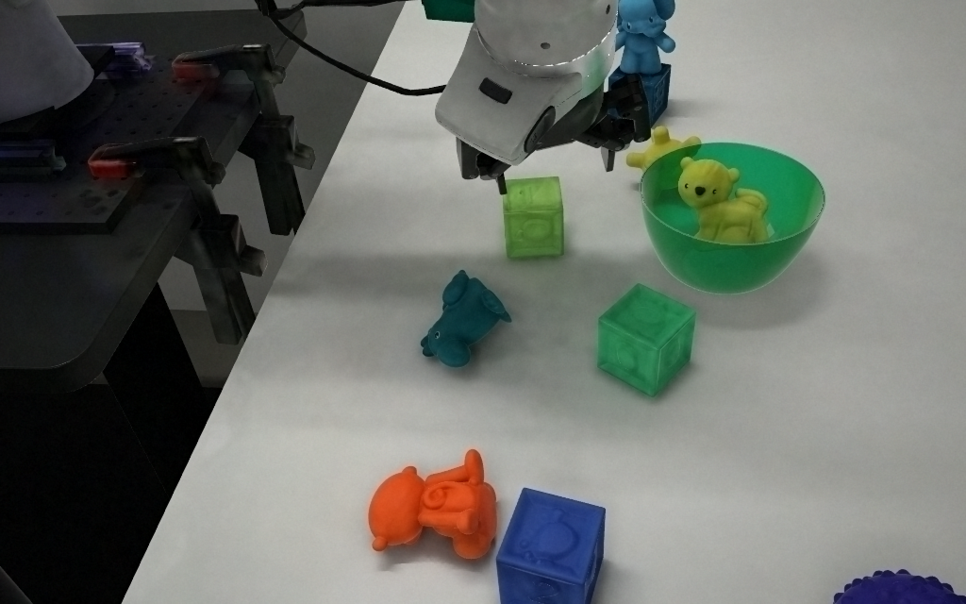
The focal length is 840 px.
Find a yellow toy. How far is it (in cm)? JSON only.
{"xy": [716, 213], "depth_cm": 73.9}
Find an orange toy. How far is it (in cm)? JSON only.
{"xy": [428, 503], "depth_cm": 54.1}
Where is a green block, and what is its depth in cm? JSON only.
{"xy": [649, 351], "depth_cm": 62.0}
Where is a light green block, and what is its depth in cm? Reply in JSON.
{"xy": [538, 226], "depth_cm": 75.9}
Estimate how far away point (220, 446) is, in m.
0.638
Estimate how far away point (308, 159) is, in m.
0.891
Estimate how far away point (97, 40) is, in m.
0.982
